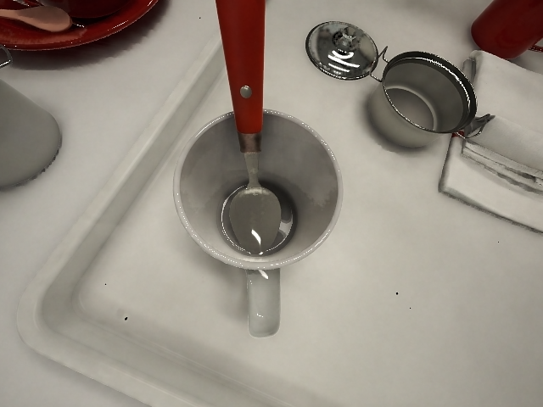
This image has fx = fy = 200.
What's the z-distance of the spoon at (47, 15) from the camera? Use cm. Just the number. 19.9
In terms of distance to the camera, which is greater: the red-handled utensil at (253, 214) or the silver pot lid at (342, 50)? silver pot lid
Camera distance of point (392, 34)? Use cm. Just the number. 26.5
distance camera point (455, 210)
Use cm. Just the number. 20.6
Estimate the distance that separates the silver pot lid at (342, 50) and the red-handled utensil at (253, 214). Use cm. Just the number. 22.7
